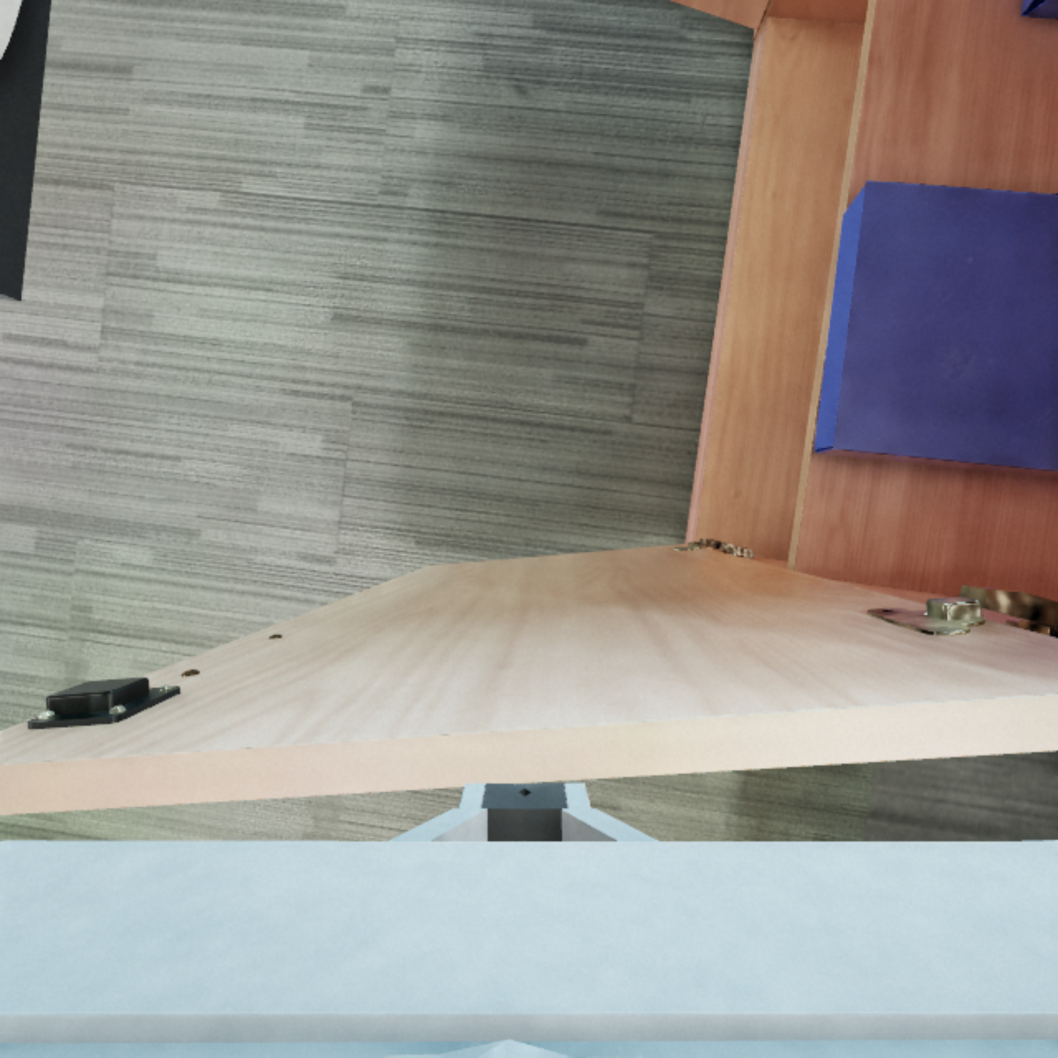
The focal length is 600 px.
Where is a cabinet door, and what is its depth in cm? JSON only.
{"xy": [579, 650], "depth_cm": 30.1}
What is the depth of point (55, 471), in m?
1.116
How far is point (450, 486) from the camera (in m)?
1.072
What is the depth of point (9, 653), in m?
1.131
